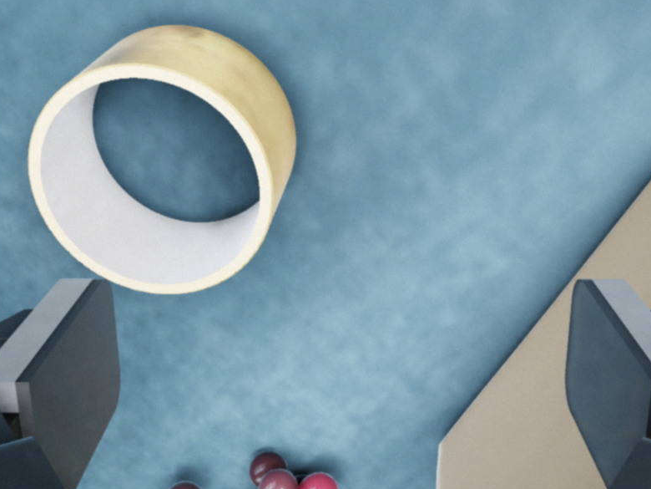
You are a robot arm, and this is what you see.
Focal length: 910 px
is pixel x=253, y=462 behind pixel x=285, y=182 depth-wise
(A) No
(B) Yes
B

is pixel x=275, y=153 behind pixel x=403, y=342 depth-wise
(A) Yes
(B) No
B

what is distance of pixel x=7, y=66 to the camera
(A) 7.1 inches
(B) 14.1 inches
B

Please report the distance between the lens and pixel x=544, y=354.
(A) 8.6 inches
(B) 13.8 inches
B

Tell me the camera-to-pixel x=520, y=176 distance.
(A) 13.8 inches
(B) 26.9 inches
A

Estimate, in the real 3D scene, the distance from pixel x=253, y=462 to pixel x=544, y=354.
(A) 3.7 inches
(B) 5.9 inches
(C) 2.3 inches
B

